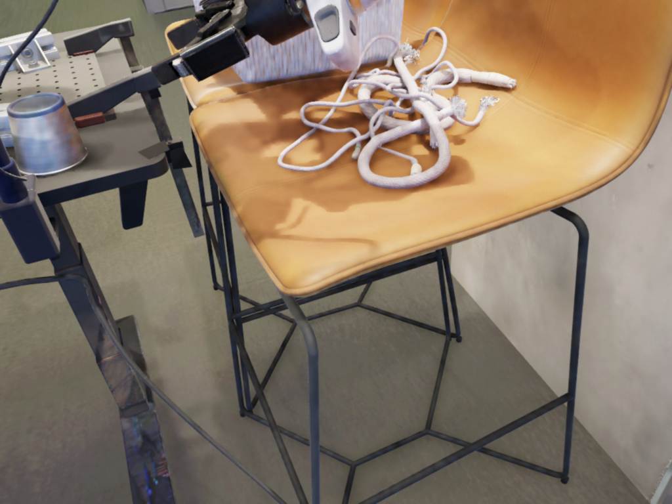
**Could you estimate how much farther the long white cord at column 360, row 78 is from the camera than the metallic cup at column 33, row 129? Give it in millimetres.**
Approximately 260 millimetres.

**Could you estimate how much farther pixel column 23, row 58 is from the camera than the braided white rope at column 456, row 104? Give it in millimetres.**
Approximately 157 millimetres.

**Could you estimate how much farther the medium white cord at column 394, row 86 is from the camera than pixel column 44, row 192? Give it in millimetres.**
Approximately 223 millimetres.

